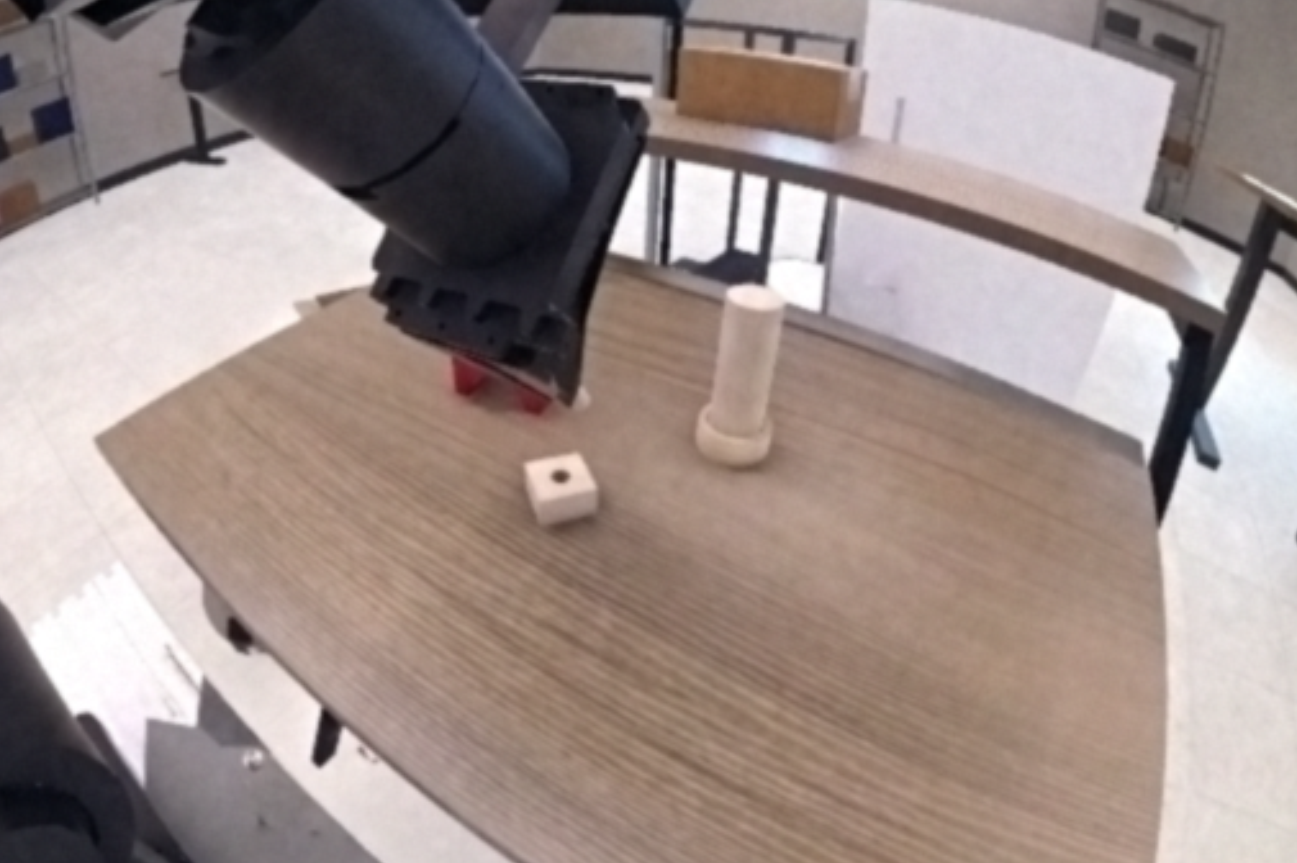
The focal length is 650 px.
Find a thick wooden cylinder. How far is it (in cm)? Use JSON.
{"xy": [748, 309], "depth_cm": 29.8}
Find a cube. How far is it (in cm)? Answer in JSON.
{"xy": [550, 499], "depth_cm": 30.3}
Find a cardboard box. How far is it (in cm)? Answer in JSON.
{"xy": [807, 98], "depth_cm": 45.8}
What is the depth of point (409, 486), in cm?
33.3
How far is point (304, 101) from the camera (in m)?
0.110
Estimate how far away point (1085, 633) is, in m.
0.252
